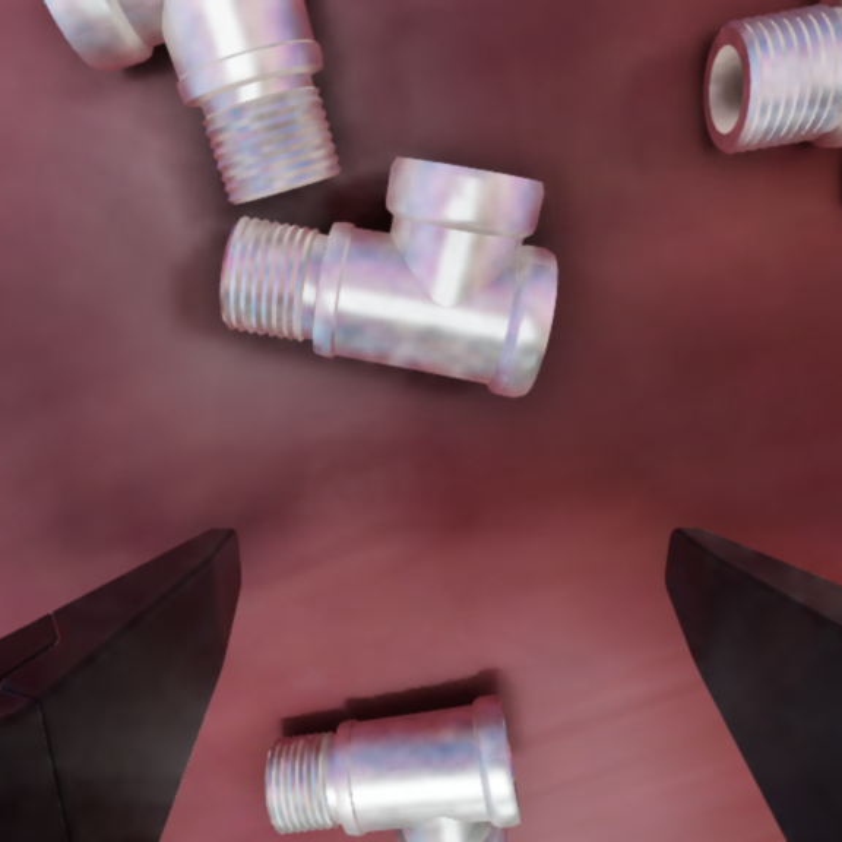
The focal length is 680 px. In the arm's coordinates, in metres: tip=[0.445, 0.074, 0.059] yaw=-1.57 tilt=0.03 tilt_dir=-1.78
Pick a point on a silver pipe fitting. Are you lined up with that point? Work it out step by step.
Silver pipe fitting: at (445, 790)
Where the gripper would land: (436, 475)
Gap right in the image: about 0.001 m
Gap up in the image: about -0.060 m
Image right, in the arm's axes = (cos(yaw), sin(yaw)) = (cos(-1.57), sin(-1.57)) = (0.001, -1.000)
Image up, in the arm's axes = (-sin(yaw), cos(yaw)) = (1.000, 0.001)
Move = gap right * image right + gap up * image up = 0.001 * (0.001, -1.000) + (-0.060) * (1.000, 0.001) = (-0.060, -0.001) m
Target = tip + move = (0.445, 0.074) + (-0.060, -0.001) = (0.385, 0.073) m
Length of the move = sqrt((-0.060)^2 + (-0.001)^2) = 0.060 m
Lined up (within 0.02 m)? 0.060 >= 0.02, so no
